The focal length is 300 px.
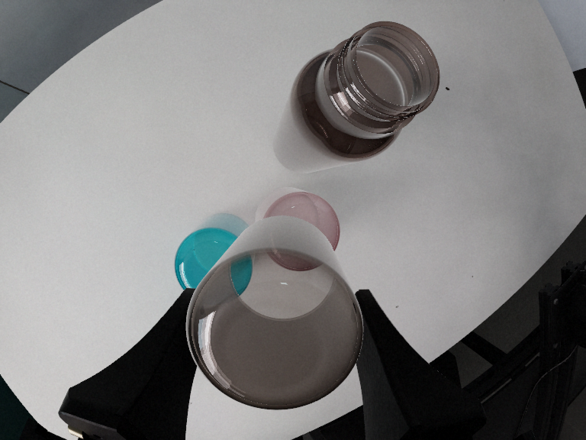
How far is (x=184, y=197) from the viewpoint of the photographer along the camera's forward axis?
1.005 feet

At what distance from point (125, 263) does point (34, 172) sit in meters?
0.17

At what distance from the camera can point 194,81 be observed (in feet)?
0.96

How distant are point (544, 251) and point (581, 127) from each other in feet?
0.92

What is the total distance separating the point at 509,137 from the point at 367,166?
0.809 feet

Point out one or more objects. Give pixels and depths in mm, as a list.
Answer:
- grey clear cup [267, 315]: 87 mm
- brown bottle [324, 108]: 128 mm

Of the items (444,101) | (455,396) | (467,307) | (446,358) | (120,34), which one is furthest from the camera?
(446,358)

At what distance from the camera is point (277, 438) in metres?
0.35

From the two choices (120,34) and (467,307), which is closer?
(120,34)

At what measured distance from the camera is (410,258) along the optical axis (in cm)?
34.9

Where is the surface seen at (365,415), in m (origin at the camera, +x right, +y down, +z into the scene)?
(0.027, 0.073, 0.094)

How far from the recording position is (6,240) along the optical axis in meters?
0.28

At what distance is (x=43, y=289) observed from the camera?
29.0 centimetres

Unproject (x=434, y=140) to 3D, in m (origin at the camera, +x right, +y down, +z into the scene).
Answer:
(0.177, -0.099, 0.337)

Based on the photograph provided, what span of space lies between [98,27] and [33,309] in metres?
0.48

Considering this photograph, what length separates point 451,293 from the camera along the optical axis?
364 mm

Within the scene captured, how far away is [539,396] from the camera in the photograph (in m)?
0.39

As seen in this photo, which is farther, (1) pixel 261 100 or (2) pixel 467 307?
(2) pixel 467 307
